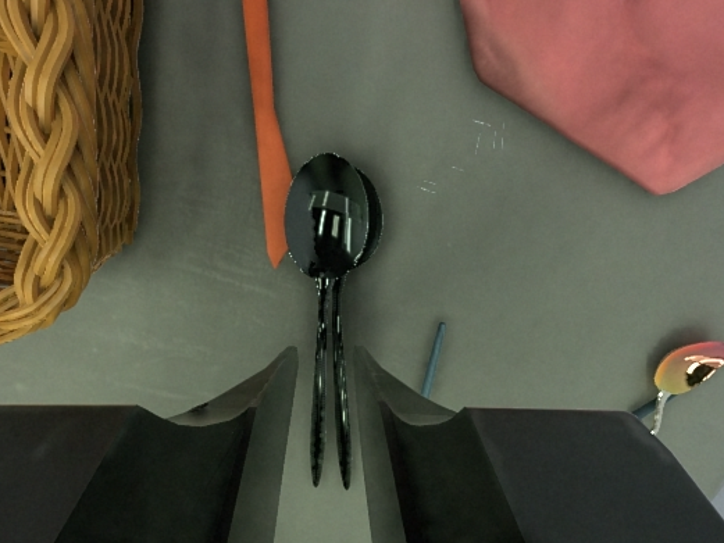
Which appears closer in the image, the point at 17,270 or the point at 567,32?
the point at 17,270

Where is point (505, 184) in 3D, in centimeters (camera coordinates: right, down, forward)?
(7.0, -4.4, 14.6)

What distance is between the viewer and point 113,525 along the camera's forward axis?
0.03 metres

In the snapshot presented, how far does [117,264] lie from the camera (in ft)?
0.45

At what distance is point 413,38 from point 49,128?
13.7 cm

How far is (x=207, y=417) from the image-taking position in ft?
0.20

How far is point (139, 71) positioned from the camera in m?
0.12

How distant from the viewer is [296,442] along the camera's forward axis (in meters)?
0.18

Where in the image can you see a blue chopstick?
[441, 332]

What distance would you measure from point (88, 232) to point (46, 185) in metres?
0.02

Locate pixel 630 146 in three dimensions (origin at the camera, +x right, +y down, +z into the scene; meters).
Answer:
(0.117, -0.055, 0.132)

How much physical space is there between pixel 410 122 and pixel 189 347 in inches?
6.59

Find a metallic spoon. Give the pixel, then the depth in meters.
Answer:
(699, 367), 0.180 meters

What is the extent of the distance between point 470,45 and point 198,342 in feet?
0.65

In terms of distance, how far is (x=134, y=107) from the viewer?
117 mm

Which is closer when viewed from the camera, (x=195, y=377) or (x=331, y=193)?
(x=331, y=193)

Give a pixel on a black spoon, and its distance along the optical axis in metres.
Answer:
(320, 186), 0.125 metres

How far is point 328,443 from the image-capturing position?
0.588 ft

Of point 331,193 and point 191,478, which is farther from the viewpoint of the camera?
point 331,193

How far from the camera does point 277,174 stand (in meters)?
0.13
